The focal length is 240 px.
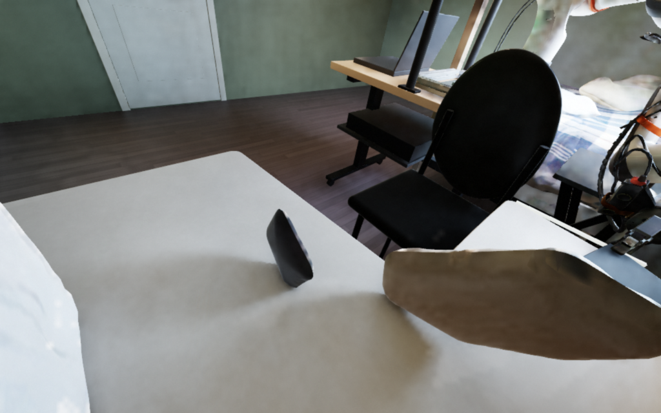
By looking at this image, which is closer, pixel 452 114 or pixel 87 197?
pixel 87 197

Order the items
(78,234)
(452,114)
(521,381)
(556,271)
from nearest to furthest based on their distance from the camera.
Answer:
(556,271), (521,381), (78,234), (452,114)

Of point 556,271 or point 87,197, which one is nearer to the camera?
point 556,271

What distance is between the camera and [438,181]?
1.977 m

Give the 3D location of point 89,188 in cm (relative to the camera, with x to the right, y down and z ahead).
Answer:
(-46.7, -3.6, 47.1)

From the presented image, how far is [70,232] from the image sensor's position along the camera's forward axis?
390 millimetres

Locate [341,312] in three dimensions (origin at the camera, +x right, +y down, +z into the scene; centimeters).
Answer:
(1.5, 15.3, 35.3)

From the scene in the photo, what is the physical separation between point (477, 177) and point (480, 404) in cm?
66.7

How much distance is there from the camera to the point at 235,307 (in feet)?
1.105

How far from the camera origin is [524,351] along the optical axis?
0.265 meters

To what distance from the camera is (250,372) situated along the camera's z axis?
0.927 feet

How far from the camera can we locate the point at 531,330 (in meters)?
0.241

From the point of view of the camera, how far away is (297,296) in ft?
1.186

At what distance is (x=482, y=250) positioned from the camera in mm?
267

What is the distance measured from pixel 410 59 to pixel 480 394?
131.9cm

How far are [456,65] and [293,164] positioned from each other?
1230mm

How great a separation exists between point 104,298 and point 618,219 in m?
1.881
